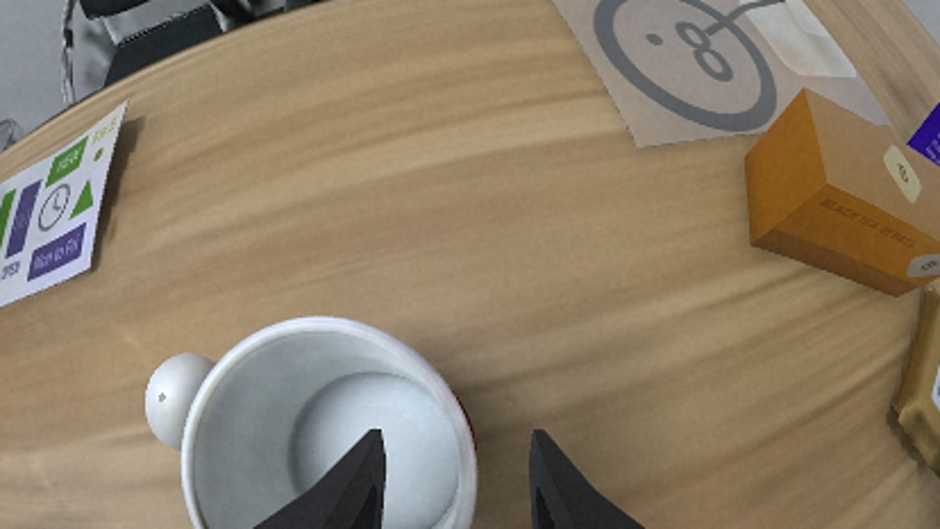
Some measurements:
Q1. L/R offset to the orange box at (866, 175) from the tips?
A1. right: 8.5 in

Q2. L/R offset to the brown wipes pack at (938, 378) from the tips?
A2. right: 12.6 in

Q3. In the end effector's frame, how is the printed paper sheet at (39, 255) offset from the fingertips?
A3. left: 12.8 in, then up: 0.4 in, then forward: 5.3 in

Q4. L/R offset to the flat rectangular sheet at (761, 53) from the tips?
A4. right: 10.2 in

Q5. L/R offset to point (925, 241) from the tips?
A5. right: 10.6 in

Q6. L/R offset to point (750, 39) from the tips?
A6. right: 9.9 in

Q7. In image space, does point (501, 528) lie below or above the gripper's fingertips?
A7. below

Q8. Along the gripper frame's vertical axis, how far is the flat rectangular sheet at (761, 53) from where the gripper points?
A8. up: 5.6 in

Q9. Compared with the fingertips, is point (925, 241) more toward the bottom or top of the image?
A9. top

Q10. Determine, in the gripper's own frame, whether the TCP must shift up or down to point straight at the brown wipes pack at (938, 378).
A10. down

